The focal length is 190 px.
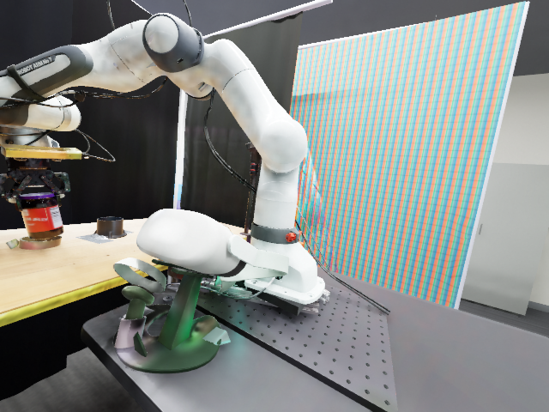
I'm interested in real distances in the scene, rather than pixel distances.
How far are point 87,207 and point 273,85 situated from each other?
1.275m

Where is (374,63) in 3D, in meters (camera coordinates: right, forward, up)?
(0.581, 1.098, 0.830)

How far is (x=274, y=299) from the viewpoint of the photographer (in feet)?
1.361

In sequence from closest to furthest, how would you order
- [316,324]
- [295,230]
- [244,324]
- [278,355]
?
1. [278,355]
2. [244,324]
3. [316,324]
4. [295,230]

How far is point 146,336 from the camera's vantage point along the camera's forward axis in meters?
0.323

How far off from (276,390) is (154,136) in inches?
60.45

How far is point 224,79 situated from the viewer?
1.433ft

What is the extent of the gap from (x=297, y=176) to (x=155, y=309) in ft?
1.471

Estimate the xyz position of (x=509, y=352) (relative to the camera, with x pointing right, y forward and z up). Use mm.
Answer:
(510, 411, -318)

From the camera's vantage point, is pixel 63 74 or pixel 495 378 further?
pixel 63 74

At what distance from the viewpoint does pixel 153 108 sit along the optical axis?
1.273 metres

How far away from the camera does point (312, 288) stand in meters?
0.446

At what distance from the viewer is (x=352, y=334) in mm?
386

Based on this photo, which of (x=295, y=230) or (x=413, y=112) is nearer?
(x=295, y=230)

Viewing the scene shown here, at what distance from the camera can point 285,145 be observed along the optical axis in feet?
1.216

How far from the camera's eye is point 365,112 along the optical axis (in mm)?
1124

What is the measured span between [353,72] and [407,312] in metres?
1.274
